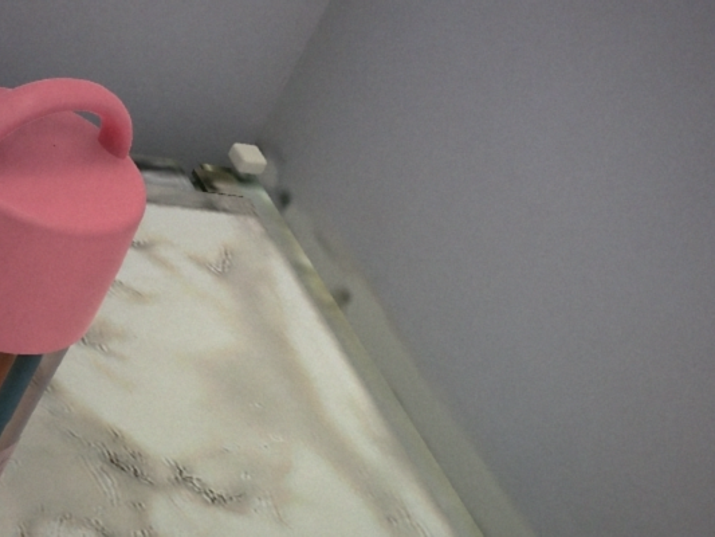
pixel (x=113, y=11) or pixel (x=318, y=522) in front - Pixel (x=318, y=522).
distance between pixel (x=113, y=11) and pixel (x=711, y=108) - 199 mm.
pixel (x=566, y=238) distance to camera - 589 mm.
